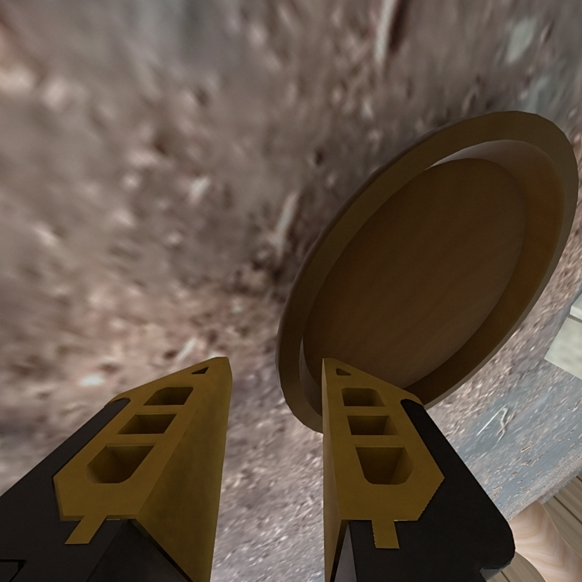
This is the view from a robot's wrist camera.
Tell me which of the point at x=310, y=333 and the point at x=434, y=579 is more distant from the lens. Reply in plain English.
The point at x=310, y=333 is the farther one.
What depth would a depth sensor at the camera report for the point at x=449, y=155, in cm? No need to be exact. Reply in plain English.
It's 9 centimetres away.
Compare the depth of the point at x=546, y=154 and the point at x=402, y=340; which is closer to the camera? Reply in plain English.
The nearer one is the point at x=546, y=154.
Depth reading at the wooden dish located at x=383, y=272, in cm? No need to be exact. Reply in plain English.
12 centimetres.
